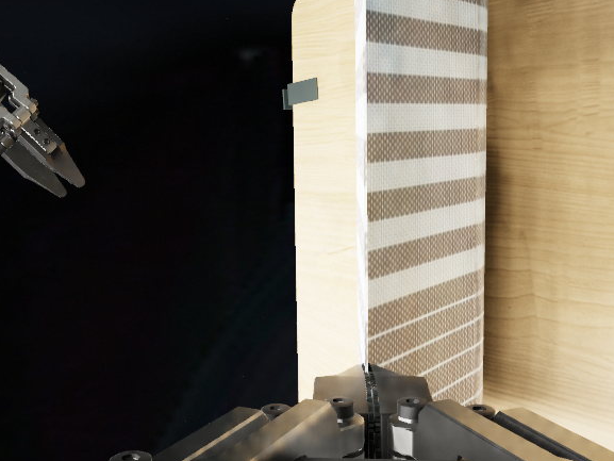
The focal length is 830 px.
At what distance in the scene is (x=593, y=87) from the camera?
48.7cm

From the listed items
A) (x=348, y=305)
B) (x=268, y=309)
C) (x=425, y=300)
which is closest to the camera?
(x=425, y=300)

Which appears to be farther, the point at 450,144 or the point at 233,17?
the point at 233,17

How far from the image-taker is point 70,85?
56.84 inches

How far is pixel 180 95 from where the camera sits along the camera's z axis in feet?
5.068

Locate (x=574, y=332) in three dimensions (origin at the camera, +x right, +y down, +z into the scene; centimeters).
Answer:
(16.4, 6.3, 51.3)

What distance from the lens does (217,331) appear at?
167.2cm

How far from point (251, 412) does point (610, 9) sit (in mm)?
403

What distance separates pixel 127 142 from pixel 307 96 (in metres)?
0.850

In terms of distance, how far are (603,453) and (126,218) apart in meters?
1.487

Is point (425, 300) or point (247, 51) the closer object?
point (425, 300)

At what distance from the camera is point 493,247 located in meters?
0.562

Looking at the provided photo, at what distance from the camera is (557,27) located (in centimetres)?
50.4

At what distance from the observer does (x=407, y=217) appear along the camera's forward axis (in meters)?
0.342

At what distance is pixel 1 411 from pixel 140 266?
366 millimetres

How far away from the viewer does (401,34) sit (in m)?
0.328

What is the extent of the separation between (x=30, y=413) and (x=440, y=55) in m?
1.335

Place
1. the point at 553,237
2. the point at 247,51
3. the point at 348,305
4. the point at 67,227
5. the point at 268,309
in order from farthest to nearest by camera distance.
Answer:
the point at 268,309, the point at 247,51, the point at 67,227, the point at 348,305, the point at 553,237

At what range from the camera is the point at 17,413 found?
1482 mm

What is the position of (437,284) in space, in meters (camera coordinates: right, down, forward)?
(0.058, 0.024, 0.368)

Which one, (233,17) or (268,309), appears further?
(268,309)

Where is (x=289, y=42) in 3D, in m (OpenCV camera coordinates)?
(-0.034, -0.379, 1.663)

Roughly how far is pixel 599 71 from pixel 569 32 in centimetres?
3.3
